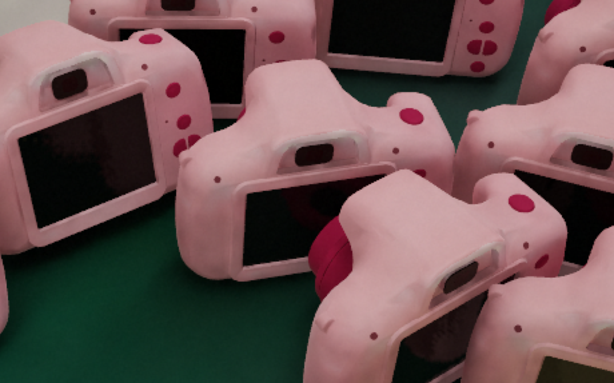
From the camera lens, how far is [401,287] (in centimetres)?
31.5

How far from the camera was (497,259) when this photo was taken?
32.8cm

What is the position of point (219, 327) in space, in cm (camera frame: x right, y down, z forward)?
(-2.7, 4.2, 37.1)

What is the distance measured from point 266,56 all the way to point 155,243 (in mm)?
74

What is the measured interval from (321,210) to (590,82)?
0.287 ft

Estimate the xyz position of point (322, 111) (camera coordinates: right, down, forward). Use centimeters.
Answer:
(0.4, -2.3, 34.9)

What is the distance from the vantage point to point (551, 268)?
35.5 cm

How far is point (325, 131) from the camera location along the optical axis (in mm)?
344

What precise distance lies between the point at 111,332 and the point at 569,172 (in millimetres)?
143

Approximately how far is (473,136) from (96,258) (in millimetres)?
123

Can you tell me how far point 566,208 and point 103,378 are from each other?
0.147 m

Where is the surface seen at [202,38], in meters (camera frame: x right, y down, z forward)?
(-0.035, -0.051, 0.405)

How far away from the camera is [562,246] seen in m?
0.349

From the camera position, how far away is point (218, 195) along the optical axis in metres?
0.350

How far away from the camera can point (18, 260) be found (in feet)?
1.256

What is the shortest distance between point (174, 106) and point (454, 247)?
0.359 feet

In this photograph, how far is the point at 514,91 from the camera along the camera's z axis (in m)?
0.457

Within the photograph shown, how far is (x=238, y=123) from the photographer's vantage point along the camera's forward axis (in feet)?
1.166
